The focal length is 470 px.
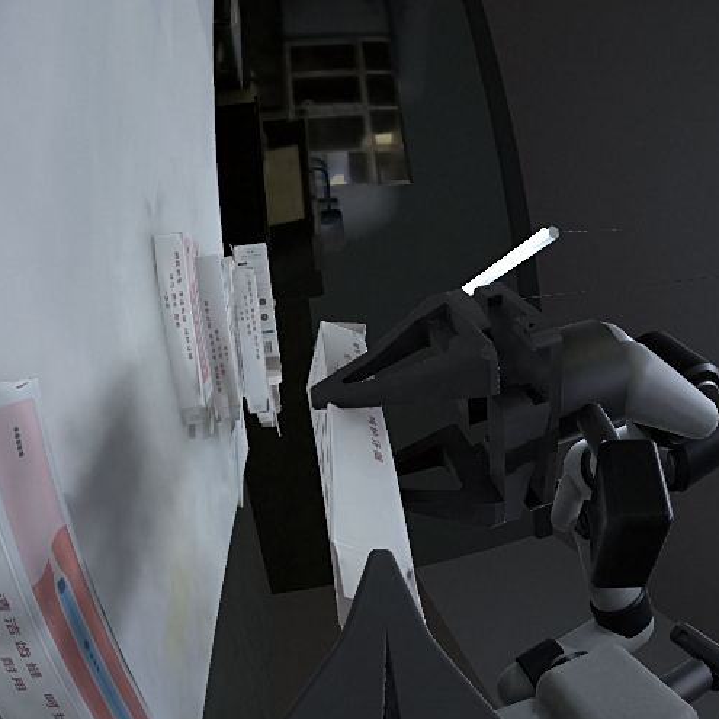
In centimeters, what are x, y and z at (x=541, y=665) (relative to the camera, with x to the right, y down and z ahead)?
(24.6, 42.6, 52.1)

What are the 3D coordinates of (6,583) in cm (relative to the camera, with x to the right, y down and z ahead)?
(-9.5, 6.2, 9.2)

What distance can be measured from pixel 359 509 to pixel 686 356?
20.0 centimetres

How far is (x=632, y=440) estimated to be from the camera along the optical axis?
150 mm

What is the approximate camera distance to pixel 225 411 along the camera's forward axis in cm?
52.3

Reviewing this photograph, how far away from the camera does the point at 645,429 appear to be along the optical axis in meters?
0.228

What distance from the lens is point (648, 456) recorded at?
141 mm

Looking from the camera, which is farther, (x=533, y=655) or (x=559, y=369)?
(x=533, y=655)

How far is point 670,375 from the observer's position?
199mm

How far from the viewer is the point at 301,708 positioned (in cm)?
5.2

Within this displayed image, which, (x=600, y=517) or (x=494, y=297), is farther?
(x=494, y=297)

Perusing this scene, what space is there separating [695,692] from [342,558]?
627 mm

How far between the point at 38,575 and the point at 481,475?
195mm

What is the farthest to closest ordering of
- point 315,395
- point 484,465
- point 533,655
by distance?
point 533,655 > point 484,465 > point 315,395

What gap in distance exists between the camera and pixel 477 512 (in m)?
0.211

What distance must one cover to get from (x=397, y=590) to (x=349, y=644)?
0.019 m

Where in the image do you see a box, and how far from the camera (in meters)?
(244, 317), 0.593 meters

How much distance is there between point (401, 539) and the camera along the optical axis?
0.145 meters
